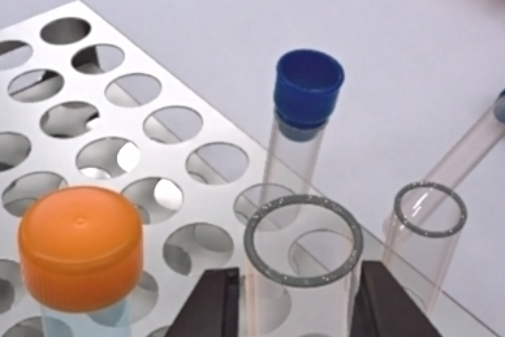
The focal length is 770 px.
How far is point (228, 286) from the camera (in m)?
0.102
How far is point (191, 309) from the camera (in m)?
0.096
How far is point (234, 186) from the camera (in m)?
0.220
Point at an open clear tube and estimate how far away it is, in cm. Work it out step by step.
Pixel: (303, 324)
Opposite edges: (247, 316), (351, 316)
Size in the image = 351 - 247 = 104 px
Physical size ~ 1.4 cm
Depth = focal length * physical size / size in the image = 770 * 1.4 / 104 = 10.4 cm
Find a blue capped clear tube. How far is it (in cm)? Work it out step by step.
Pixel: (283, 176)
Opposite edges: (266, 157), (316, 165)
Size in the image = sqrt((316 - 266)**2 + (165 - 157)**2) = 51 px
Physical size ~ 1.3 cm
Depth = focal length * physical size / size in the image = 770 * 1.3 / 51 = 19.6 cm
